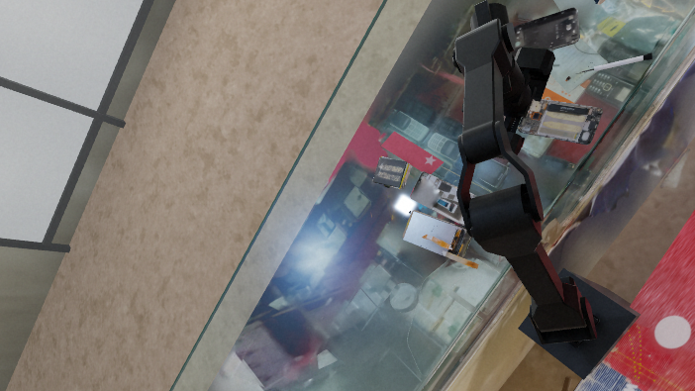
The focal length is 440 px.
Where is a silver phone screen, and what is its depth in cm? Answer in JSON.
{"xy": [436, 230], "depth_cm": 92.4}
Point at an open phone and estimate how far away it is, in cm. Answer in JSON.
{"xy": [577, 118], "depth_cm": 79.9}
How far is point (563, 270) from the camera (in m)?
0.790
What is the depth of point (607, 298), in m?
0.749
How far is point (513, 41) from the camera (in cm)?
58.8
